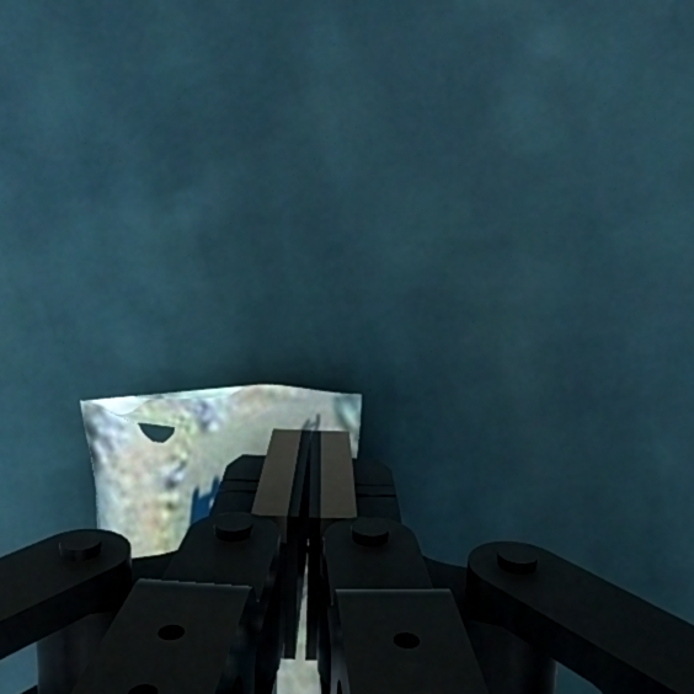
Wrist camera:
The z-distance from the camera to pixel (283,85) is 176 millimetres.
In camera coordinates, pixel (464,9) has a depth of 176 millimetres.
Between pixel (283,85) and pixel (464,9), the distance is 40 millimetres.
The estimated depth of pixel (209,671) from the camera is 79 millimetres.
